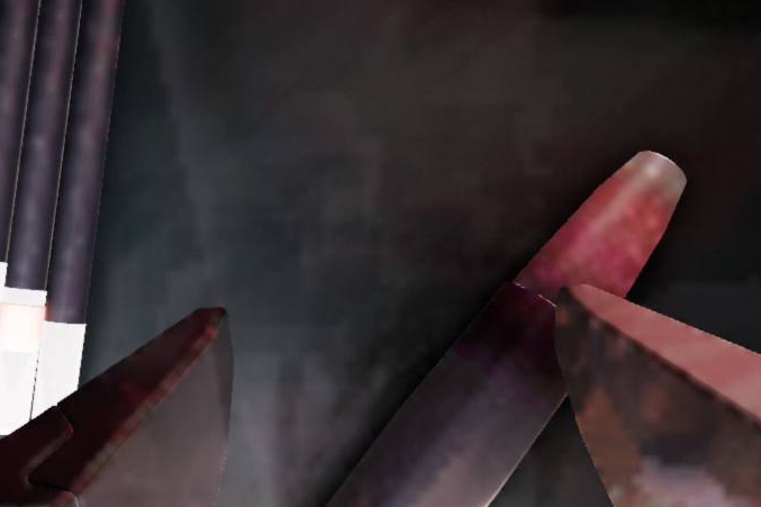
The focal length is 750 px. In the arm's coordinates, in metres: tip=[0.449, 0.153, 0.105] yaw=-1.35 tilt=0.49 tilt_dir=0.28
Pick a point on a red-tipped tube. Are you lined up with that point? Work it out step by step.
Red-tipped tube: pixel (513, 389)
Where the gripper would land: (387, 324)
Error right in the image: about 0.022 m
Error up in the image: about -0.012 m
Image right, in the arm's axes = (cos(yaw), sin(yaw)) = (cos(-1.35), sin(-1.35)) = (0.219, -0.976)
Image up, in the arm's axes = (-sin(yaw), cos(yaw)) = (0.976, 0.219)
Move = error right * image right + error up * image up = 0.022 * (0.219, -0.976) + (-0.012) * (0.976, 0.219) = (-0.007, -0.024) m
Target = tip + move = (0.449, 0.153) + (-0.007, -0.024) = (0.442, 0.129) m
Distance to move = sqrt((-0.007)^2 + (-0.024)^2) = 0.025 m
Lined up (within 0.02 m)? 0.025 >= 0.02, so no
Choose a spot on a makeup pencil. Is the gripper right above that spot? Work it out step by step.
Makeup pencil: pixel (48, 128)
Where the gripper would land: (387, 324)
Error right in the image: about -0.068 m
Error up in the image: about 0.045 m
Image right, in the arm's axes = (cos(yaw), sin(yaw)) = (cos(-1.35), sin(-1.35)) = (0.219, -0.976)
Image up, in the arm's axes = (-sin(yaw), cos(yaw)) = (0.976, 0.219)
Move = error right * image right + error up * image up = -0.068 * (0.219, -0.976) + 0.045 * (0.976, 0.219) = (0.029, 0.076) m
Target = tip + move = (0.449, 0.153) + (0.029, 0.076) = (0.478, 0.229) m
Distance to move = sqrt(0.029^2 + 0.076^2) = 0.081 m
Lined up (within 0.02 m)? 0.081 >= 0.02, so no
